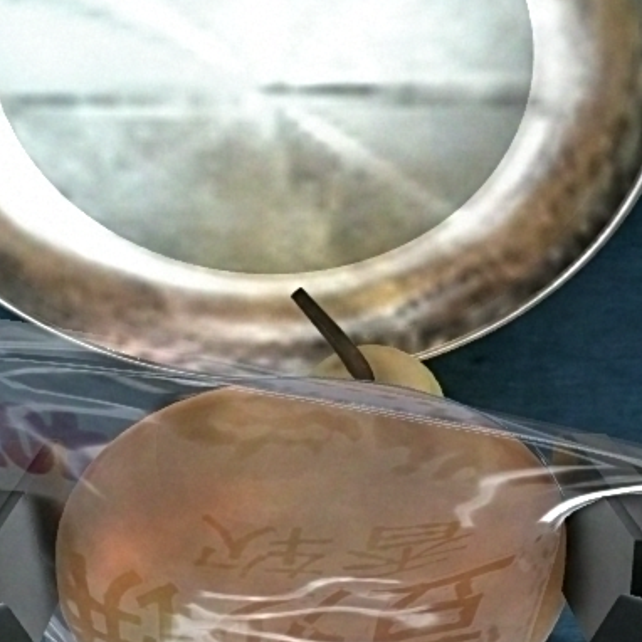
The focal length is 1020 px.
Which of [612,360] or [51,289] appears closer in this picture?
[51,289]

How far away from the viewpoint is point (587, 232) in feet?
0.636

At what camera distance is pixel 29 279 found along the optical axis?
20.6 cm

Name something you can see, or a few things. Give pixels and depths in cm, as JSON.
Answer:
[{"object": "wrapped pastry", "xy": [357, 538], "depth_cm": 12.8}]

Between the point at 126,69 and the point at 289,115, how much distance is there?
3.0cm

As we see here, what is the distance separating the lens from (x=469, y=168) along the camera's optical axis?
19.5 centimetres

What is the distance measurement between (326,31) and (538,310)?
0.088 m

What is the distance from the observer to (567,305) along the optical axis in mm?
228

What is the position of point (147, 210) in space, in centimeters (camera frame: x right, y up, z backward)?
(-3.4, 2.2, -20.2)

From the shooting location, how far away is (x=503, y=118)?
18.6cm

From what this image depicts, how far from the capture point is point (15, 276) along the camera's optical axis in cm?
20.5

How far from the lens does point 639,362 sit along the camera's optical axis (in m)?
0.244

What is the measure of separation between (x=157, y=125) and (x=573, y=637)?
0.259 m

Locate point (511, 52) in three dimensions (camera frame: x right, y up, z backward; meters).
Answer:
(0.033, 0.046, -0.176)

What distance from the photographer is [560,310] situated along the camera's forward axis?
9.03 inches

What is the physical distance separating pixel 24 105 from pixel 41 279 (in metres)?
0.039

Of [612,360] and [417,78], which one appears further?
[612,360]
